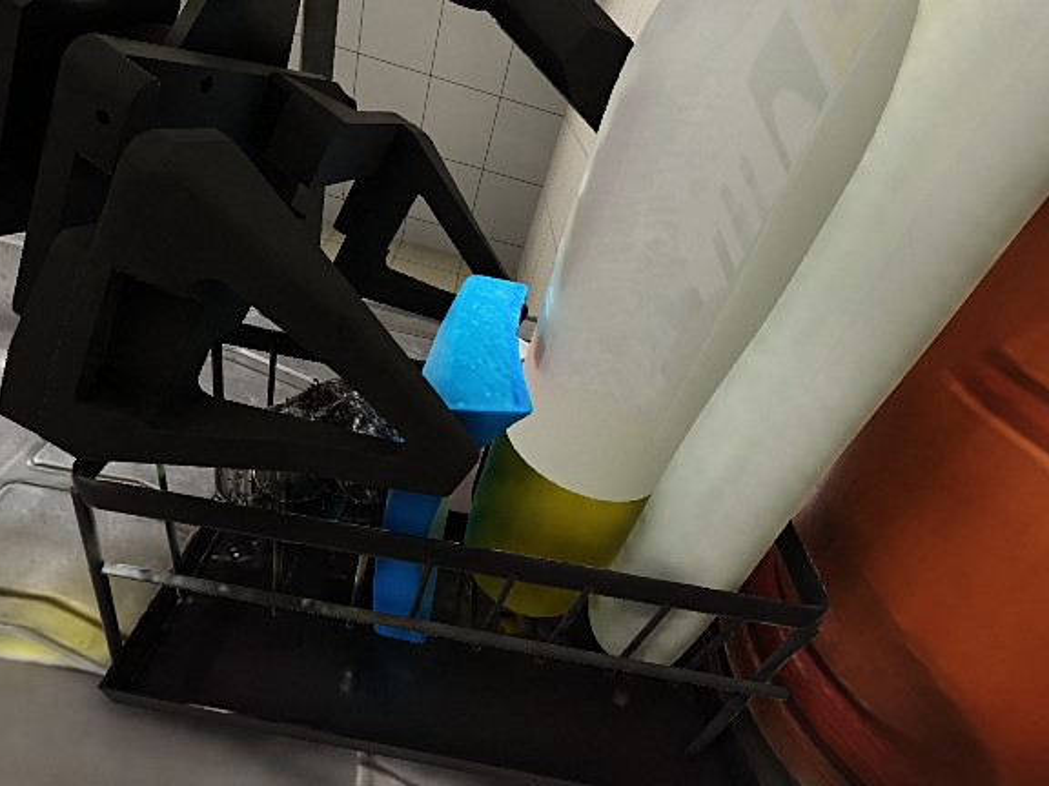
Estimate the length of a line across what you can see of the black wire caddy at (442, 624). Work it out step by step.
Real size ≈ 11.4 cm
Edges: (430, 765), (452, 511)
Size in pixels = √((452 − 430)² + (765 − 511)²) = 255 px
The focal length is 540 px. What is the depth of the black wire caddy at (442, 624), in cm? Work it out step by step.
Depth = focal length × real size ÷ size in pixels = 540 × 11.4 ÷ 255 = 24.1 cm
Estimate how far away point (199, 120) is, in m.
0.126
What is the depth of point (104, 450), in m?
0.105
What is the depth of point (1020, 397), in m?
0.158
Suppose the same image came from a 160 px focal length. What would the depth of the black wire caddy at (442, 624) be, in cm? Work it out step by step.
Depth = focal length × real size ÷ size in pixels = 160 × 11.4 ÷ 255 = 7.2 cm
